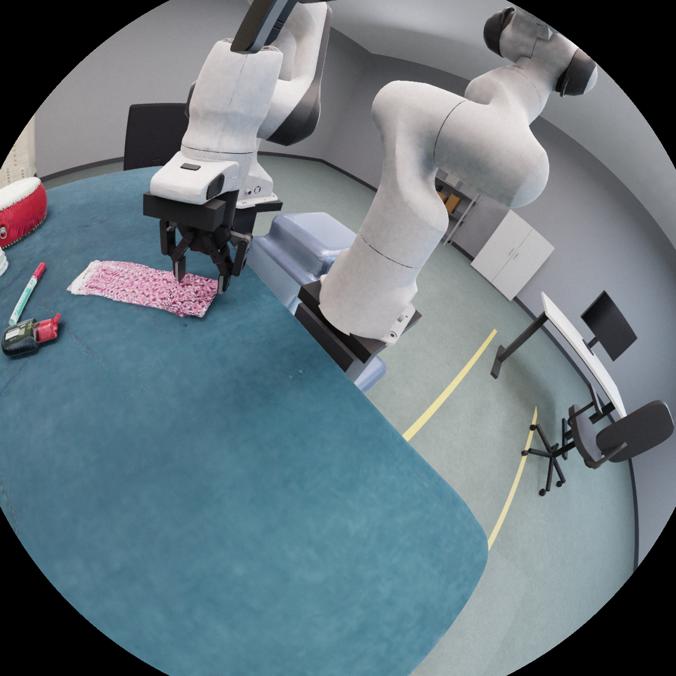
Query: Could you work out the distance between the pink card at column 195, row 297 and the spot at pixel column 143, row 142?
Result: It's about 154.0cm.
Query: Could you work out the distance between the spot at pixel column 74, row 344 and the pink speckled strip at column 124, row 279?
Result: It's about 14.5cm.
Query: Could you work out the distance between the spot at pixel column 398, row 231 and the spot at pixel column 75, row 385?
Result: It's about 45.6cm.
Query: Could you work out the distance between the spot at pixel column 178, row 517 and the spot at pixel column 318, row 374?
Result: It's about 26.0cm.
Query: Determine whether the pink card at column 195, row 297 is located at a distance greater than 20cm from the camera. True or false?
Result: True
